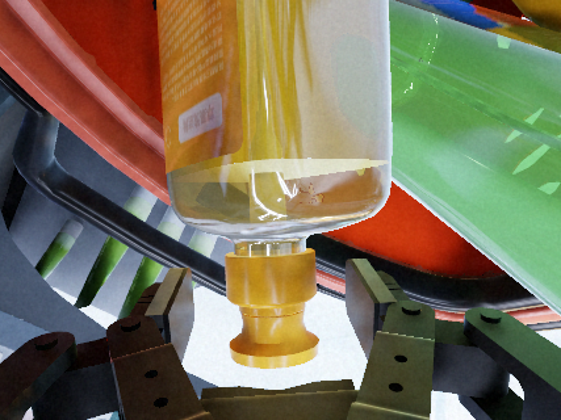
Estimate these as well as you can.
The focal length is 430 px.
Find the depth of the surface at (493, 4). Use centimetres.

~33.7 cm

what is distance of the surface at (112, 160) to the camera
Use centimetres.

~19.8 cm

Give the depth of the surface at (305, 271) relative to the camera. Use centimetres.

~15.7 cm

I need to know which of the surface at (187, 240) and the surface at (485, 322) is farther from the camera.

the surface at (187, 240)

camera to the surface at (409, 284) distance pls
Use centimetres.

~22.3 cm

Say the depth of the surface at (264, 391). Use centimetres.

~8.6 cm

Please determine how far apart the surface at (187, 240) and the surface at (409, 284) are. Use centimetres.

~51.1 cm

